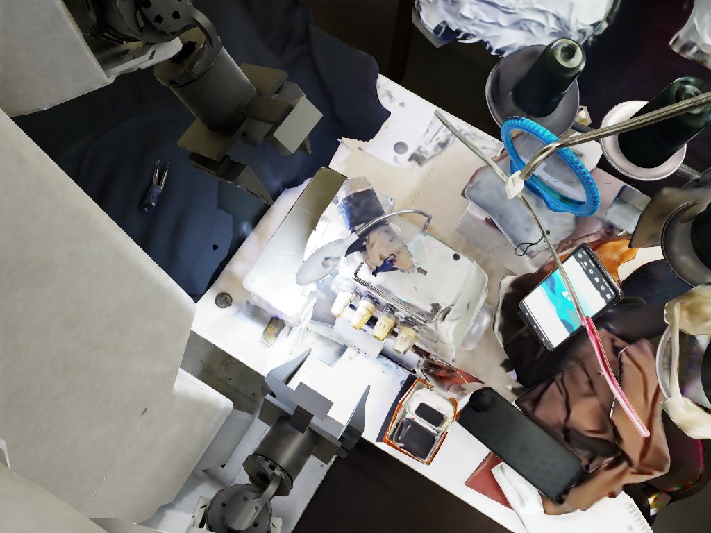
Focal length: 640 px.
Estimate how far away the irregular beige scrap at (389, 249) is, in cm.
72.2
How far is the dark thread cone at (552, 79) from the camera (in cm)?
67.0
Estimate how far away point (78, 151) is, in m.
0.935
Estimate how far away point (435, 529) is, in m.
1.541
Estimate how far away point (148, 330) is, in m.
0.386
